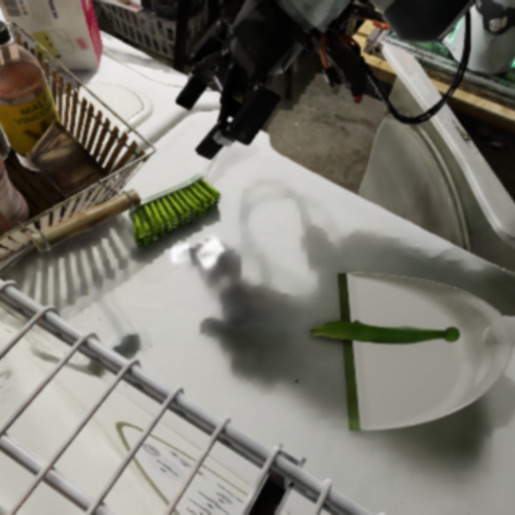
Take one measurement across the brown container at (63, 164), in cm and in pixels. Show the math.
Real size: about 5.6 cm
Edge pixels: (49, 179), (82, 145)
Size in pixels = sqrt((82 - 49)^2 + (179 - 145)^2) = 47 px
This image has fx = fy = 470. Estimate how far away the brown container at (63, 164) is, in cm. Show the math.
Distance from the camera = focal length * real size / size in pixels = 470 * 5.6 / 47 = 56.0 cm
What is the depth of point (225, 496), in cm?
41.2
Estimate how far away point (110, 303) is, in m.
0.567
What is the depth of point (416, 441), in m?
0.512
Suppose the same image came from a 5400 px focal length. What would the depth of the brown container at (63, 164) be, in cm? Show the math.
Distance from the camera = focal length * real size / size in pixels = 5400 * 5.6 / 47 = 643.4 cm
